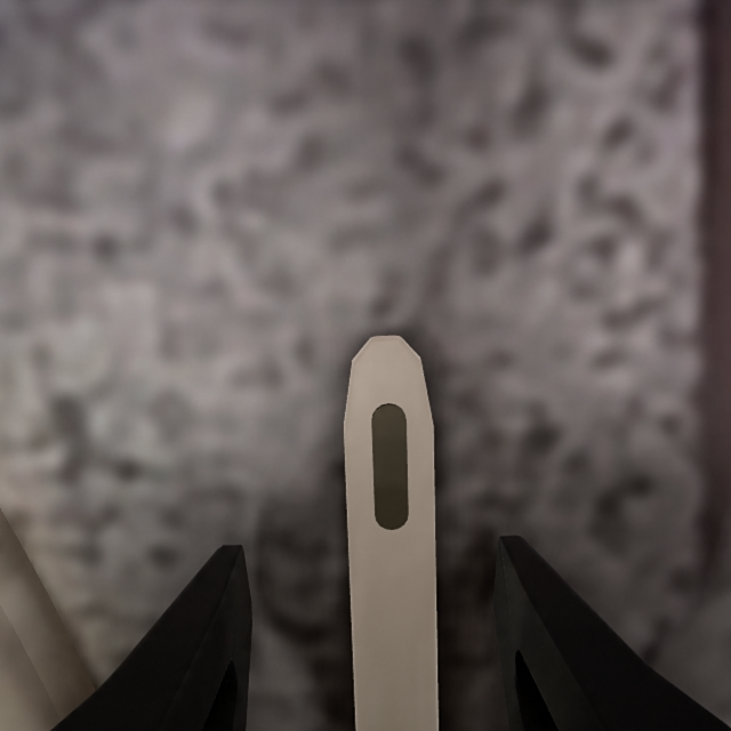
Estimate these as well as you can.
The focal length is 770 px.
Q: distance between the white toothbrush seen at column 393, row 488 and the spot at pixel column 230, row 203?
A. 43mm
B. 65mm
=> A
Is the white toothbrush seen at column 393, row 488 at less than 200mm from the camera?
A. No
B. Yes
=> B
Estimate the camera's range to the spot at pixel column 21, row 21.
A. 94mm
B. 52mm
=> A
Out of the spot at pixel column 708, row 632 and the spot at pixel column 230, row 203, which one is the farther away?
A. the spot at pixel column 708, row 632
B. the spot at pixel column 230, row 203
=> A
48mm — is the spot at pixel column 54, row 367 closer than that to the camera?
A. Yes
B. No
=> B
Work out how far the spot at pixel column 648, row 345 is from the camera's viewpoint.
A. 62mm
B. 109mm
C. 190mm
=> B
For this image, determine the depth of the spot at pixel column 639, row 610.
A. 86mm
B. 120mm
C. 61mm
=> B
